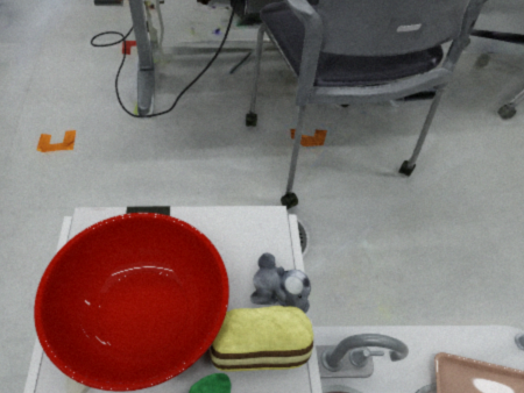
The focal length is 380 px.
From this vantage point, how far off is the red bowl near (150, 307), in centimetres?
36.3 centimetres.
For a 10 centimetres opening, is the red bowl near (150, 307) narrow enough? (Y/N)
N.
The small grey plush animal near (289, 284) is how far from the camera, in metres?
0.336 metres.
